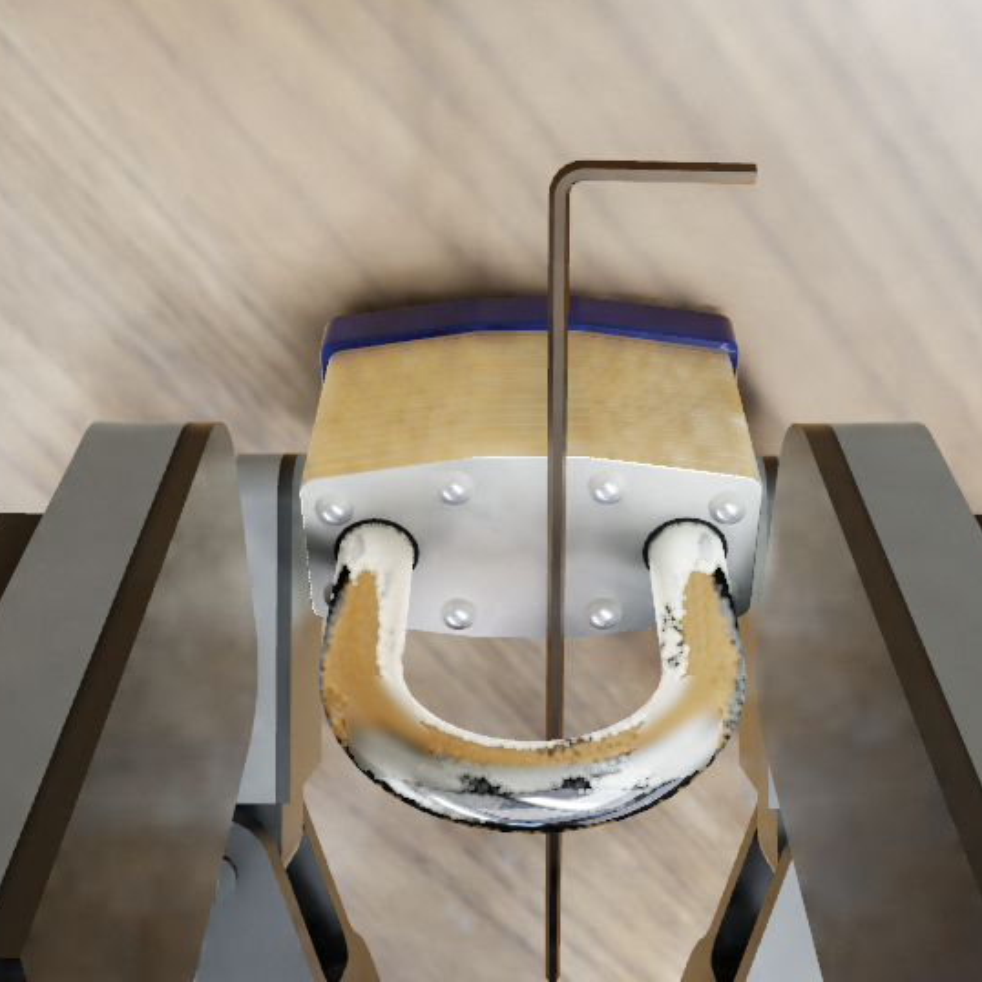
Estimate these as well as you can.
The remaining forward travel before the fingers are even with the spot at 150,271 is 10.2 centimetres.
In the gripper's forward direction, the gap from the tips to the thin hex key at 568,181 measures 6.1 centimetres.
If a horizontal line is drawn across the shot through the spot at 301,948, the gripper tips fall above it.
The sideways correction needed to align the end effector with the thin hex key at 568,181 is 0.6 centimetres to the right.
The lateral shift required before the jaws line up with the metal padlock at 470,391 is 0.4 centimetres to the left.
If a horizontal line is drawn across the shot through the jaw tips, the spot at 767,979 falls below it.
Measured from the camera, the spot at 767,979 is 14.9 centimetres away.
